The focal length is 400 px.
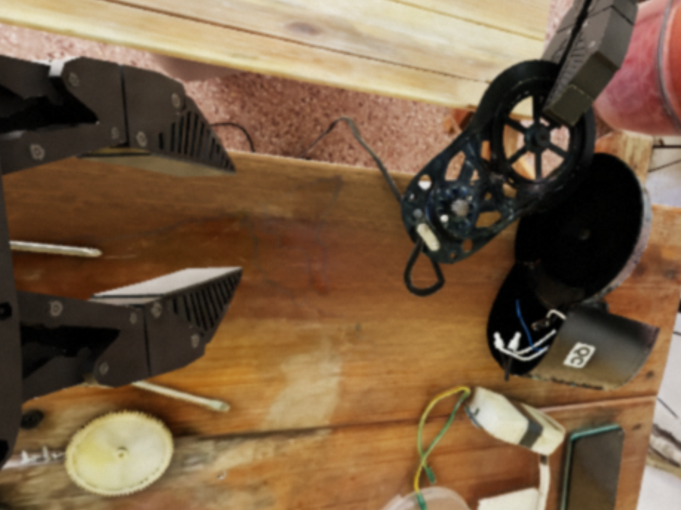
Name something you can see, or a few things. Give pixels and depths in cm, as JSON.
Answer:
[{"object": "long black cord", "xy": [420, 243], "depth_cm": 27.7}, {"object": "black appliance housing", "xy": [586, 350], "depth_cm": 30.8}, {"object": "cream taped box", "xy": [539, 427], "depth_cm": 36.2}, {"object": "black phone", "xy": [583, 498], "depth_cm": 44.6}, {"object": "cream plastic gear", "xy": [104, 464], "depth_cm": 32.6}]

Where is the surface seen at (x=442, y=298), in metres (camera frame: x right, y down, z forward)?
(0.099, 0.042, 0.375)

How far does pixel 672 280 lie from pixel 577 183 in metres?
0.260

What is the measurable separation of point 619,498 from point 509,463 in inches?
7.75

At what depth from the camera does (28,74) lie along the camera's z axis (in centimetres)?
10.2

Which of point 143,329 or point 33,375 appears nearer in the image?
point 33,375

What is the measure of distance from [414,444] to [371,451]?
0.146 feet

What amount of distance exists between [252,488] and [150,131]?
33.3cm

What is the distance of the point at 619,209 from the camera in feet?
0.979

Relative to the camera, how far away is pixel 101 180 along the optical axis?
0.998 ft

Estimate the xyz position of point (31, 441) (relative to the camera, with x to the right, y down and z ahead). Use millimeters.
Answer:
(-218, 134, 324)

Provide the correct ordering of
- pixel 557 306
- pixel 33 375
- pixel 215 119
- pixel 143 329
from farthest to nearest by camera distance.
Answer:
pixel 215 119 > pixel 557 306 > pixel 143 329 > pixel 33 375

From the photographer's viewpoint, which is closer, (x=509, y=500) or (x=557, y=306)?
(x=557, y=306)

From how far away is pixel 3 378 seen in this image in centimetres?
7.4

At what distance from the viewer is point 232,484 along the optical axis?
1.188 ft

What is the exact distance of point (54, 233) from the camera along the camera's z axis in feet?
0.998

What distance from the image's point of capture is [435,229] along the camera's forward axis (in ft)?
0.936

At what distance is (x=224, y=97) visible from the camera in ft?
3.313
